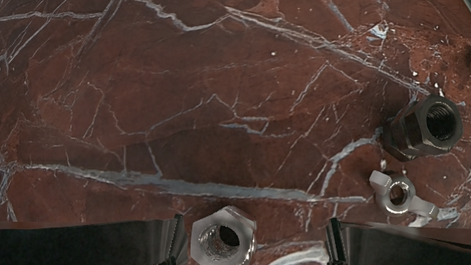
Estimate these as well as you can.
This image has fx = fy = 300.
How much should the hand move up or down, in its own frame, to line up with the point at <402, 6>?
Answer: 10.3 cm up.
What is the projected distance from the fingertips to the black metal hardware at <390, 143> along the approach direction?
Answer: 5.9 cm.
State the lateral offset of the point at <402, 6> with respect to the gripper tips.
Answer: 8.8 cm to the right.
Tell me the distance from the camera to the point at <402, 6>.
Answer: 16.2 cm.
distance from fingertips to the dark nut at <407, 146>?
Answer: 8.2 cm.
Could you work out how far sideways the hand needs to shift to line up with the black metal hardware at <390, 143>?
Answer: 6.2 cm to the right.
